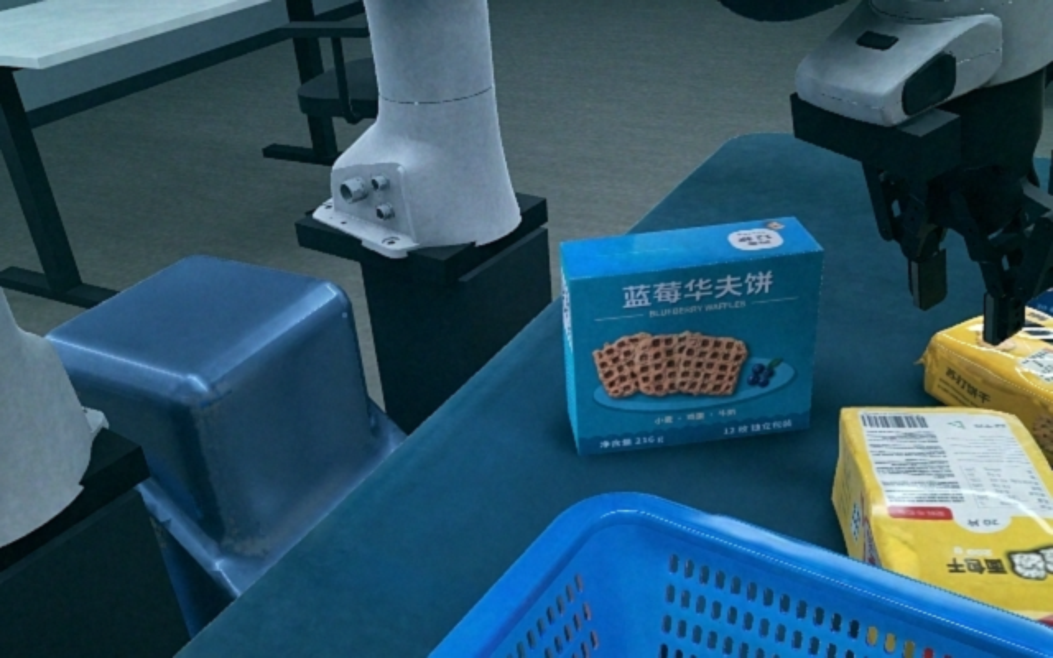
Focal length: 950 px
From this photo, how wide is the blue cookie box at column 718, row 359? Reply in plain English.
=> It's about 0.165 m across.
